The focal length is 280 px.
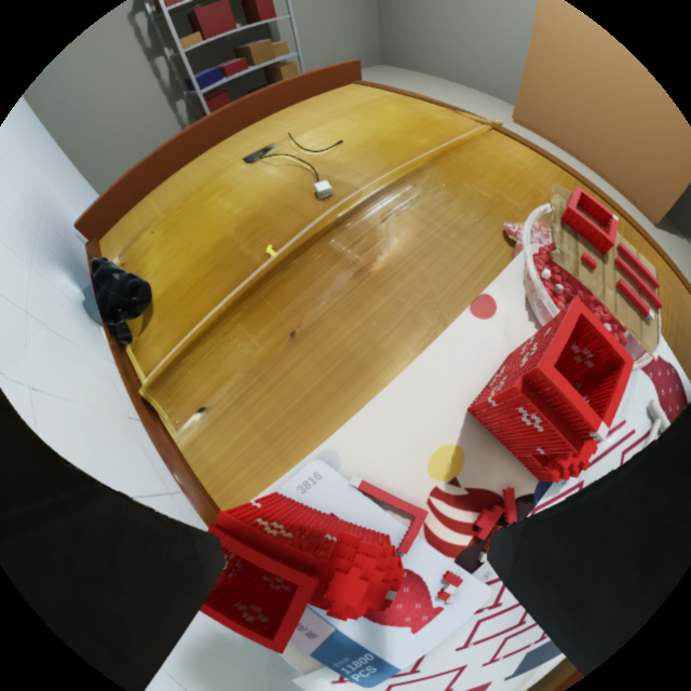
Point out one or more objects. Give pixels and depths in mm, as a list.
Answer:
- black bag (114, 288): 628 mm
- red square brick ring (574, 218): 175 mm
- red brick bar (649, 314): 141 mm
- red toy brick model (283, 555): 100 mm

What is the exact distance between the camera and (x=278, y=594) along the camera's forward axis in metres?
0.122

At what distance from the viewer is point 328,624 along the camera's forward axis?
0.141 meters

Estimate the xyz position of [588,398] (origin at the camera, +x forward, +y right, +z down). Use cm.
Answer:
(12.1, 14.4, 3.2)

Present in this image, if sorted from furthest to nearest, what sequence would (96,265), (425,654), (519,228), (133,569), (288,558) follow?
(96,265)
(519,228)
(425,654)
(288,558)
(133,569)

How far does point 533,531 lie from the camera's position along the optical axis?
0.046m

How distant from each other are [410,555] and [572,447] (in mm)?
132

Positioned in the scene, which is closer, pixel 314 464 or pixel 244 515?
pixel 244 515

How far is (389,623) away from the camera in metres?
0.137

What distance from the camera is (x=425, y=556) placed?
0.157 m

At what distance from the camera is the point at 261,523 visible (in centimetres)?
11.9

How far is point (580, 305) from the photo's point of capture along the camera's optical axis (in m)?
0.116

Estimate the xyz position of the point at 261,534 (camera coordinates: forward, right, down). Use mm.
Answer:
(104, -38, 86)

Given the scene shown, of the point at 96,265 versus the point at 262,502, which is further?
the point at 96,265

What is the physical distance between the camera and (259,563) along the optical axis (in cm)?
9.4

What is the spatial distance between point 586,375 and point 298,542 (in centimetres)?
19.7

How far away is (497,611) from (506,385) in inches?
7.69

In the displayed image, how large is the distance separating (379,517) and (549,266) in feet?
0.874
